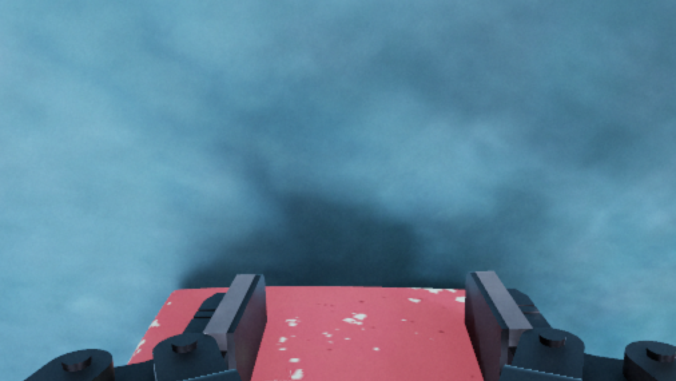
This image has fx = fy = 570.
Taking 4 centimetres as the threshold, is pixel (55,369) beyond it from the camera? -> yep
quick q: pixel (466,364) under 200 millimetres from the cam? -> yep
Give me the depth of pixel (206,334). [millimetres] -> 116 millimetres
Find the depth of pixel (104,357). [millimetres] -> 108 millimetres
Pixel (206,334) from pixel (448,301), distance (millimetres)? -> 78 millimetres
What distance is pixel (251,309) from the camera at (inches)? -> 5.4 inches
